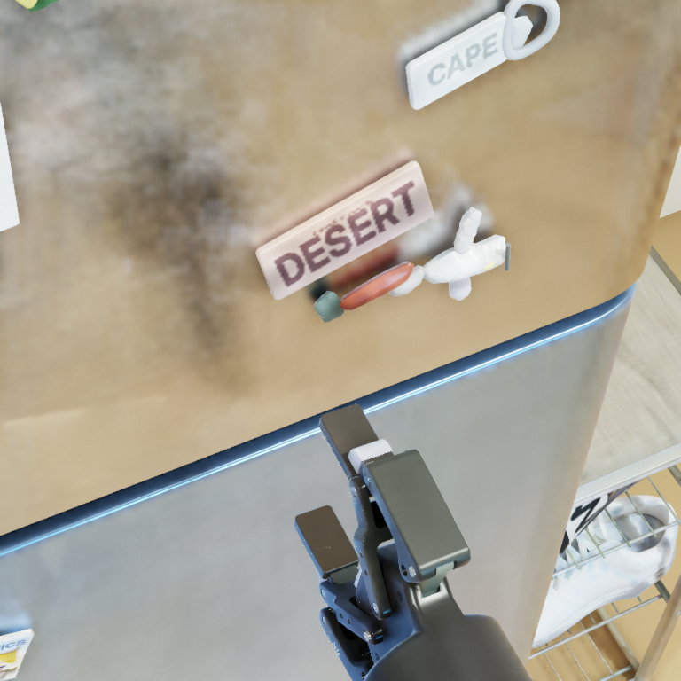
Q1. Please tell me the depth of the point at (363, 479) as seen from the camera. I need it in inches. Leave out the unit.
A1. 30.5

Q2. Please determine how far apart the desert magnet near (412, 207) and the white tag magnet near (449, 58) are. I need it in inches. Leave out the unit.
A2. 3.7

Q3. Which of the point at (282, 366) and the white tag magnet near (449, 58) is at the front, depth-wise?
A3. white tag magnet near (449, 58)

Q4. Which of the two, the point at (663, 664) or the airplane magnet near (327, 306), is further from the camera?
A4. point at (663, 664)

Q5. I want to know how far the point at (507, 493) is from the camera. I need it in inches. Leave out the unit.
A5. 42.8

